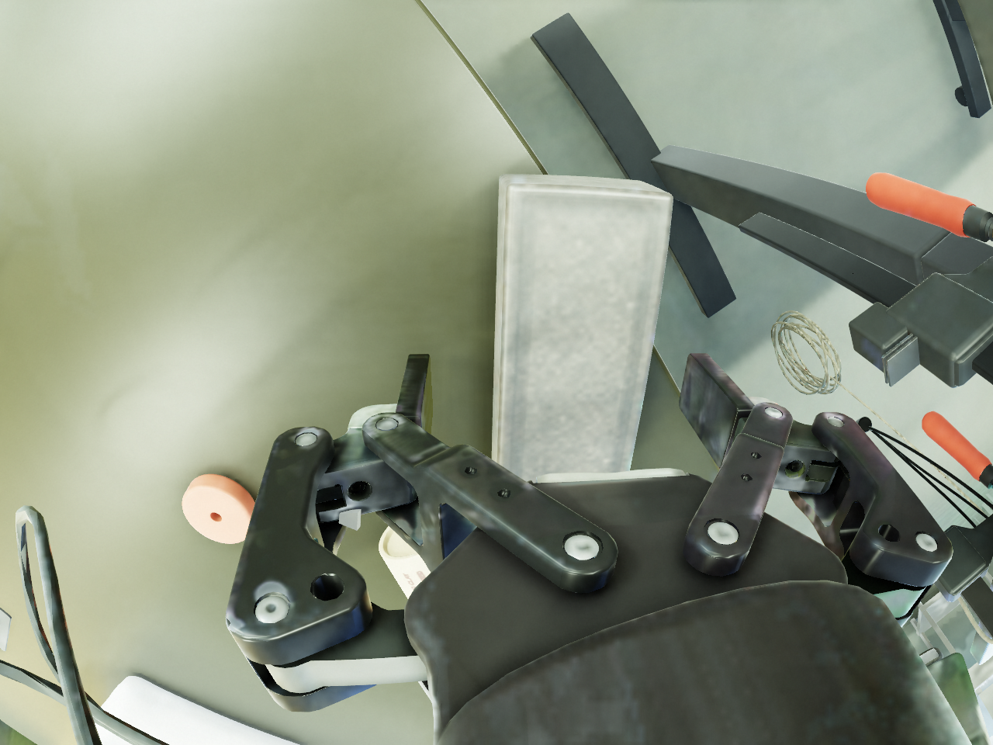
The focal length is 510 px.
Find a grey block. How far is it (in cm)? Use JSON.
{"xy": [588, 307], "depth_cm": 15.4}
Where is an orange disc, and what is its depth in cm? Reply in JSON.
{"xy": [228, 519], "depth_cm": 20.9}
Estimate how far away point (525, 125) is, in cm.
80.5
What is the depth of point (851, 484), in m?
0.10
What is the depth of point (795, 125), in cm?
81.4
